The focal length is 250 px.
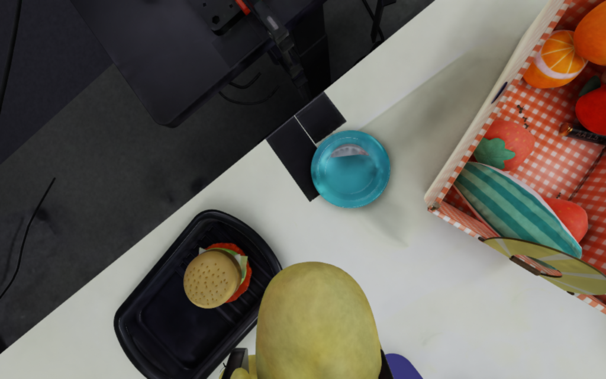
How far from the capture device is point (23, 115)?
4.405 feet

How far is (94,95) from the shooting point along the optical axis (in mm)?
1278

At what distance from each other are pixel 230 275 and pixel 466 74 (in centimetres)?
37.3

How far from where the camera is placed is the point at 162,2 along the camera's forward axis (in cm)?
34.7

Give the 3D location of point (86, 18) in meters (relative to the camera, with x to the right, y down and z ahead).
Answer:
(-0.310, -0.244, 0.364)

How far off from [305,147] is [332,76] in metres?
0.886

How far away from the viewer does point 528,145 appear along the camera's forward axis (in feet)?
0.828

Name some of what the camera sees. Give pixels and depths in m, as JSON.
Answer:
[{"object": "toy burger", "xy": [232, 268], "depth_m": 0.303}, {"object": "teal plate", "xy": [363, 170], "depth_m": 0.327}]

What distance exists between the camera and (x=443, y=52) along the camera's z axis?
0.313 metres

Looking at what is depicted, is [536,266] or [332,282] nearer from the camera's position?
[332,282]

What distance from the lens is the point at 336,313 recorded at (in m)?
0.091

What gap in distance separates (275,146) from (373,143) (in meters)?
0.129

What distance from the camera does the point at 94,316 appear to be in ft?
1.294

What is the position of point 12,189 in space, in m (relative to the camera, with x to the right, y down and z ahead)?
(-1.559, -0.002, 1.363)

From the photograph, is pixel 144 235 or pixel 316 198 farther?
pixel 144 235

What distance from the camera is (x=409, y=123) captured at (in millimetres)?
321

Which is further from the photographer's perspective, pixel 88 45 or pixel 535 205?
pixel 88 45

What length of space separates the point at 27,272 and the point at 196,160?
114.2 centimetres
